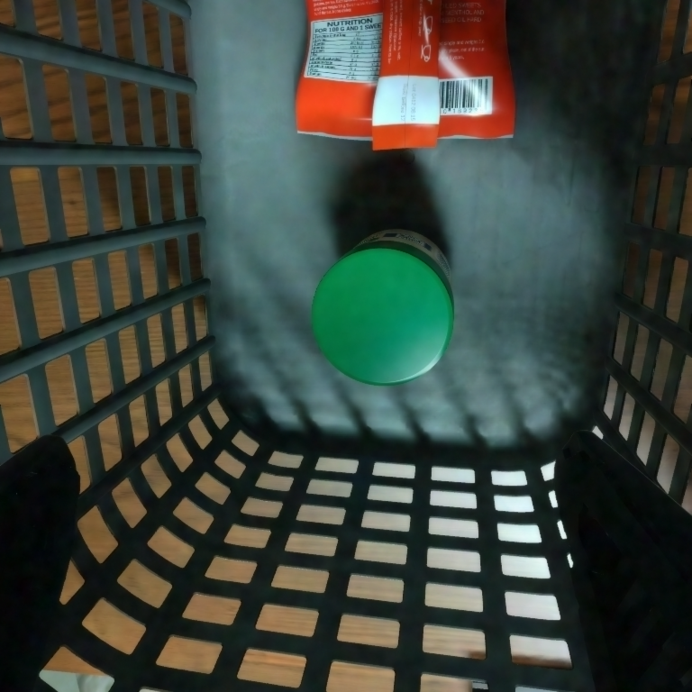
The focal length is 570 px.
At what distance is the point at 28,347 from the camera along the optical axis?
211mm

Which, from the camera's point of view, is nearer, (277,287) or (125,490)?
(277,287)

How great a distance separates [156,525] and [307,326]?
143 mm

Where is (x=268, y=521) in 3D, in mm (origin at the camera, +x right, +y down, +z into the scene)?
(-42, 93, 303)

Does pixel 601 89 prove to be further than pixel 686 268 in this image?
No

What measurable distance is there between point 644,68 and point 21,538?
0.314 metres

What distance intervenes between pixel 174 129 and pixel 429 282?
0.513ft

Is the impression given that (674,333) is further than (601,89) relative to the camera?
No

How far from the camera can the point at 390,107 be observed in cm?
27.4

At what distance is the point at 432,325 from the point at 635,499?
0.582 ft

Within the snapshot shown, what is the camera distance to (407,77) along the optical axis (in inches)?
10.59

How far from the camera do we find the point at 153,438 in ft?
0.960

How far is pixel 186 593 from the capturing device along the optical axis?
0.257 meters

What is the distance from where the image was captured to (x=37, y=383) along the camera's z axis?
0.216 m

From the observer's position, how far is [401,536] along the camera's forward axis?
29.1 cm

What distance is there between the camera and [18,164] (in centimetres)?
20.0

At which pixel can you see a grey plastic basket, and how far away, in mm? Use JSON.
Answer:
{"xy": [582, 115], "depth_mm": 292}

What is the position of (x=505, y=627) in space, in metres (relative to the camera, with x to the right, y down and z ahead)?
(0.067, 0.119, 0.240)
